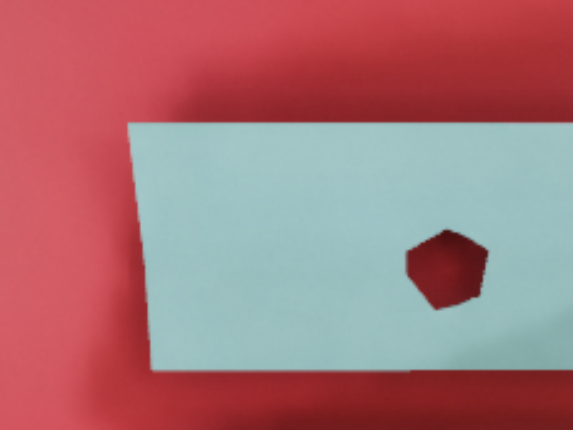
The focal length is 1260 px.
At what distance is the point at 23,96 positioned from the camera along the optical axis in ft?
0.393

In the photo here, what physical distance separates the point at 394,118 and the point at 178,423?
3.7 centimetres

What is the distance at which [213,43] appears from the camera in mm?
117

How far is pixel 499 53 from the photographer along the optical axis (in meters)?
0.113

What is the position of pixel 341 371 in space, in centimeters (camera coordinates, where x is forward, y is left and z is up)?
(12.2, -0.5, -1.5)

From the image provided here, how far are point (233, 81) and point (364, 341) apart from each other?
27 millimetres

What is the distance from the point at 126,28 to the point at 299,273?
0.027 m

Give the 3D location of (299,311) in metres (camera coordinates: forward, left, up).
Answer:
(0.119, -0.001, -0.009)

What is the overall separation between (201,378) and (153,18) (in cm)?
3.5

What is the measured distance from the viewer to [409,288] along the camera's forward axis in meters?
0.117

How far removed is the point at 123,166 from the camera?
0.394 feet

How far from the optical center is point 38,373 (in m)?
0.126

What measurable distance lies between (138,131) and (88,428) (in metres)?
0.032

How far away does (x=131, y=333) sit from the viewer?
0.124 meters

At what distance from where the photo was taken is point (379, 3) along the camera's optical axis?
11.4cm

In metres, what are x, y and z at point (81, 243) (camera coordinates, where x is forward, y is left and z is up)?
(0.122, 0.019, -0.003)

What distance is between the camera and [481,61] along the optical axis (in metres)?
0.114
